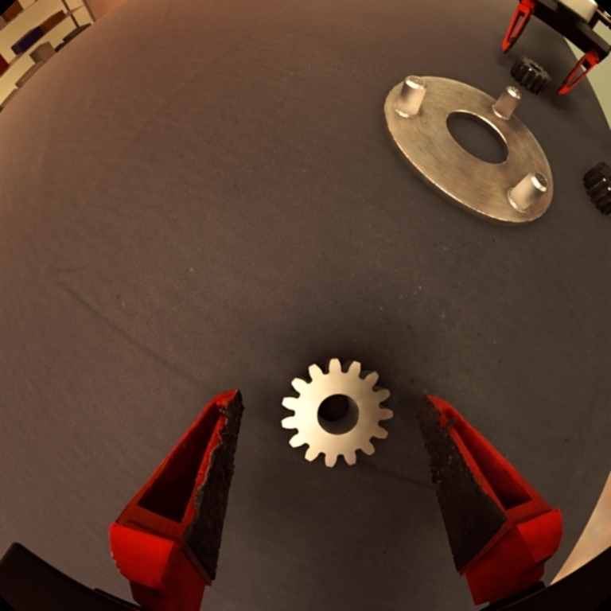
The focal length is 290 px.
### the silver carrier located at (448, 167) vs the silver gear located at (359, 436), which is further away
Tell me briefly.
Probably the silver carrier.

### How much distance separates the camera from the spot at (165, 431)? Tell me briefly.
4.8 in or so.

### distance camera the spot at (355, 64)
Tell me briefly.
Depth: 6.9 in.

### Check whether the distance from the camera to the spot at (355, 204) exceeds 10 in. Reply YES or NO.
NO

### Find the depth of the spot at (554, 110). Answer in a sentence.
The spot at (554, 110) sits about 7.0 in away.

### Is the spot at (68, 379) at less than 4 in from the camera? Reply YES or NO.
NO

